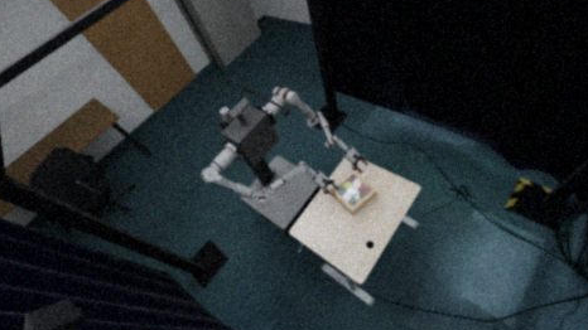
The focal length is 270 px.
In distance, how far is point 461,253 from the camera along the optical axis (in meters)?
2.227

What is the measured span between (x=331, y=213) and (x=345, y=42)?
186.9cm

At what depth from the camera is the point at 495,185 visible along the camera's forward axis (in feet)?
8.034

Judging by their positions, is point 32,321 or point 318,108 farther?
point 318,108

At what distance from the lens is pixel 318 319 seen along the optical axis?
221.8cm

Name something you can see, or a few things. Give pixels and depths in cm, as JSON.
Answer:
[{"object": "light wooden tea box", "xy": [352, 193], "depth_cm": 192.6}]

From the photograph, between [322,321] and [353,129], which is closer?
[322,321]

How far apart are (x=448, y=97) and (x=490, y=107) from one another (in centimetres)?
34.5

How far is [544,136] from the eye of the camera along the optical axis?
2097 millimetres

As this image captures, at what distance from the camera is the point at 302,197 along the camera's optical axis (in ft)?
7.911

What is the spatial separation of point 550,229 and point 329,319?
1879 millimetres

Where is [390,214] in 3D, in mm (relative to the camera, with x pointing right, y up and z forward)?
(656, -337, 1861)

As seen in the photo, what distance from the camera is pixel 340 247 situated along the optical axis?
5.983ft

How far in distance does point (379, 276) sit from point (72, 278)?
6.760 feet

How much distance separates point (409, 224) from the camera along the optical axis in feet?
7.914

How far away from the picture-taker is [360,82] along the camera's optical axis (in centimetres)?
315.3

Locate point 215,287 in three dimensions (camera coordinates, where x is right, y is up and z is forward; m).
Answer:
(-0.735, -1.149, 2.556)

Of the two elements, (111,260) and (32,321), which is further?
(111,260)
